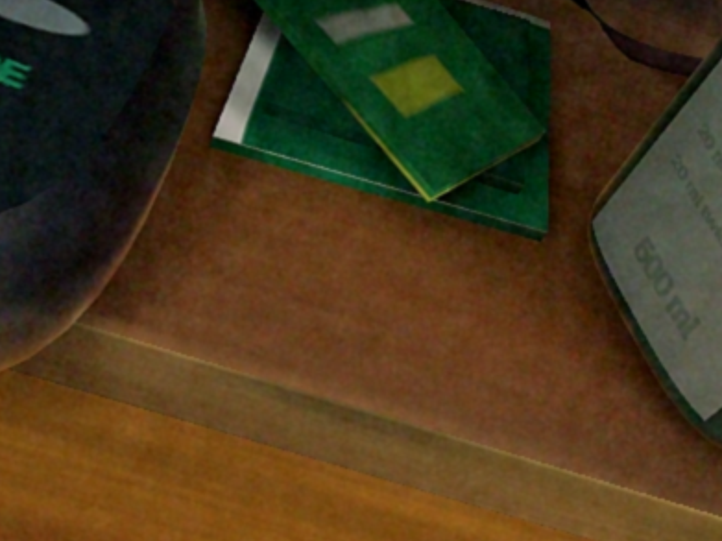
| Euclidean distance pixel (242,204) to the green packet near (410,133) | 0.043m. |
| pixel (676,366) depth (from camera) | 0.234m. |
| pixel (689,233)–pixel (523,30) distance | 0.092m. |
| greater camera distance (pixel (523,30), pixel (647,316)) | Pixel (523,30). |
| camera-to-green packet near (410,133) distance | 0.247m. |
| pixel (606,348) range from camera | 0.245m. |
